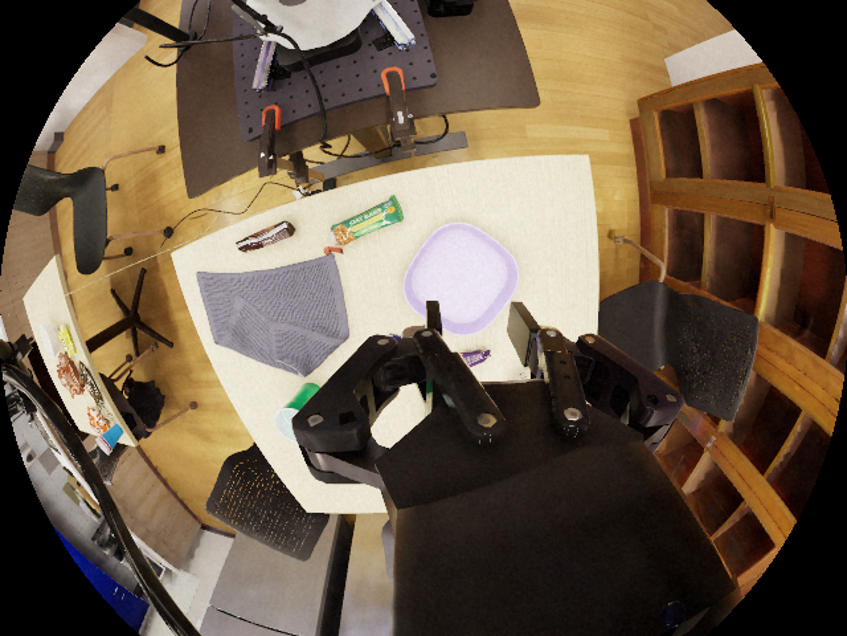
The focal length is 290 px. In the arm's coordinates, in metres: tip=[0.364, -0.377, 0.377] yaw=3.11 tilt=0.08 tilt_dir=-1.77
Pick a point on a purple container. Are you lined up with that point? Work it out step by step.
Purple container: at (477, 264)
Spot straight below the gripper: (437, 242)
Offset right in the picture ≈ 0.070 m
Offset up in the picture ≈ -0.038 m
Picture right, in the arm's axes = (cos(yaw), sin(yaw)) = (cos(3.11), sin(3.11)) = (-1.000, 0.032)
Picture up, in the arm's axes = (-sin(yaw), cos(yaw)) = (-0.032, -1.000)
Move = offset right × picture right + offset up × picture up = 0.070 × (-1.000, 0.032) + (-0.038) × (-0.032, -1.000) = (-0.069, 0.040) m
Goal = tip + move = (0.364, -0.377) + (-0.069, 0.040) = (0.295, -0.337) m
Length of the move = √((-0.069)² + 0.040²) = 0.080 m
Lined up (within 0.02 m)? 0.080 ≥ 0.02, so no
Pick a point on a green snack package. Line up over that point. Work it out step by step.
Green snack package: at (354, 228)
Spot straight below the gripper: (437, 242)
Offset right in the picture ≈ -0.140 m
Offset up in the picture ≈ 0.030 m
Picture right, in the arm's axes = (cos(yaw), sin(yaw)) = (cos(3.11), sin(3.11)) = (-1.000, 0.032)
Picture up, in the arm's axes = (-sin(yaw), cos(yaw)) = (-0.032, -1.000)
Move = offset right × picture right + offset up × picture up = -0.140 × (-1.000, 0.032) + 0.030 × (-0.032, -1.000) = (0.139, -0.034) m
Goal = tip + move = (0.364, -0.377) + (0.139, -0.034) = (0.503, -0.411) m
Length of the move = √(0.139² + (-0.034)²) = 0.143 m
Already lined up (within 0.02 m)? 0.143 ≥ 0.02, so no
